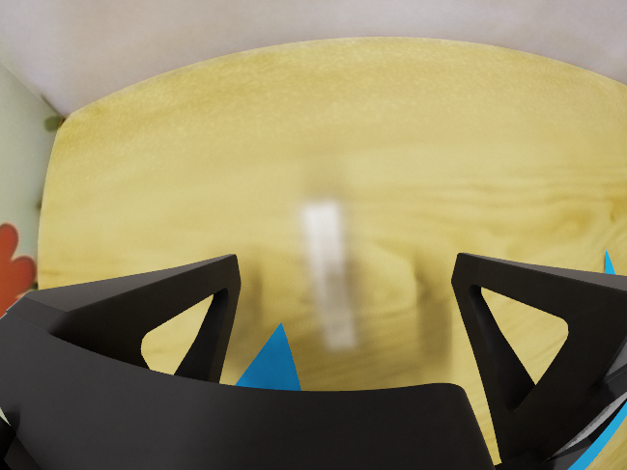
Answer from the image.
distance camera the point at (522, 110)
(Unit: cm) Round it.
17
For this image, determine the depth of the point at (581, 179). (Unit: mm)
156
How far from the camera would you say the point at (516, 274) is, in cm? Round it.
6
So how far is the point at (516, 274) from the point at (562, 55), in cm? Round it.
33
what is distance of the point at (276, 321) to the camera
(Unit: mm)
149
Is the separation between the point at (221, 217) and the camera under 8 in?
Yes
